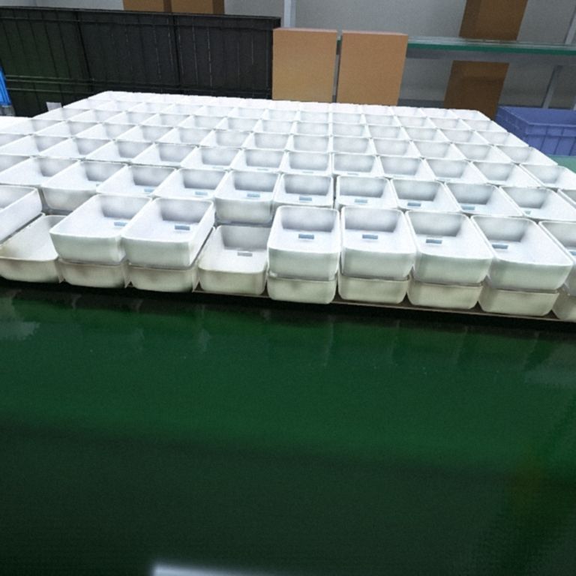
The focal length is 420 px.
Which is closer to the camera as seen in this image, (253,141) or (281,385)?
(281,385)

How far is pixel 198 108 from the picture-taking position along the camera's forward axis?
52.8 cm

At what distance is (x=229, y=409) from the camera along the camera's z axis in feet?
0.59

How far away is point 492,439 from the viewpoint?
6.78 inches

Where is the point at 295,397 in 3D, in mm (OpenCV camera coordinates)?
(4, 49, 187)

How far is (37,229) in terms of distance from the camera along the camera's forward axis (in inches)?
10.76

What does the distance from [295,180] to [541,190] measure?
0.18 metres

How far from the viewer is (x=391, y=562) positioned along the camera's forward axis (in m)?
0.13

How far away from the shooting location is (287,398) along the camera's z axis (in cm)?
18.6

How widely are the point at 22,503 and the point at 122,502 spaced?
34 mm

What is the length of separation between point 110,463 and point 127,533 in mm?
29

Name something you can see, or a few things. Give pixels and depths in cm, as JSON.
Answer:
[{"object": "white rectangular container", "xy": [227, 137], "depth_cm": 42.3}]

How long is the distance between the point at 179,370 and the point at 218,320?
41mm

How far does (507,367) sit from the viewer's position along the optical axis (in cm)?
20.8

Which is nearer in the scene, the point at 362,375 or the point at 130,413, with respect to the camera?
the point at 130,413

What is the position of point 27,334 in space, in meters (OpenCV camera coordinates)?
(-0.135, 0.024, 0.216)

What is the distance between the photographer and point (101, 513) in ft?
0.47

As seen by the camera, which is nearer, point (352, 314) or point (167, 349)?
point (167, 349)
